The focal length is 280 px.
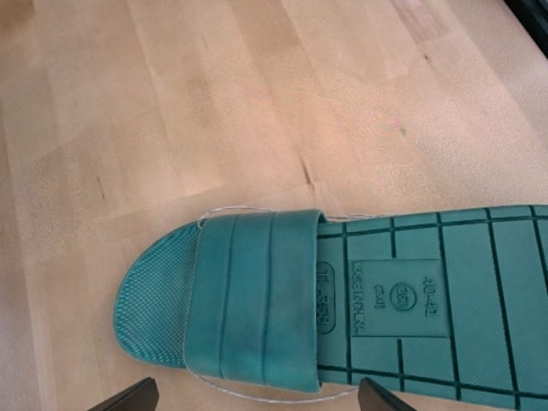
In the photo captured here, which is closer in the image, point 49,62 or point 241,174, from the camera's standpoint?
point 241,174

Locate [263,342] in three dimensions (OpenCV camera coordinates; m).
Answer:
(-0.005, 0.069, 0.142)

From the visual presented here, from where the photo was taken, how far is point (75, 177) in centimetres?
24.2

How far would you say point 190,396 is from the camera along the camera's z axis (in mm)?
196

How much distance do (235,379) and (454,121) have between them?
0.250 metres

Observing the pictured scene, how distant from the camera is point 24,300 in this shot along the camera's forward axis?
219 mm

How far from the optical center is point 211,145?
242 mm

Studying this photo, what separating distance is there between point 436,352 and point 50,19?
429 millimetres

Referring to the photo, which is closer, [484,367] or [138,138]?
[484,367]

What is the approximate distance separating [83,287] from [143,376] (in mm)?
82

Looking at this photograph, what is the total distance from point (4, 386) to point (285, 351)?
0.723 feet

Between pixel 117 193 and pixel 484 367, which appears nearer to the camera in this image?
pixel 484 367

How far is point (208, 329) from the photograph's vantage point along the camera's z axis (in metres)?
0.153

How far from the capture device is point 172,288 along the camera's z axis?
200 millimetres

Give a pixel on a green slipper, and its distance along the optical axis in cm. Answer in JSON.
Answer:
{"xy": [215, 306], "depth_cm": 15.4}

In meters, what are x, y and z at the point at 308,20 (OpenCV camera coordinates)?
(0.033, -0.176, 0.268)

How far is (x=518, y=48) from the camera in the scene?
24.7cm

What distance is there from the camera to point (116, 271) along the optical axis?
22.0 cm
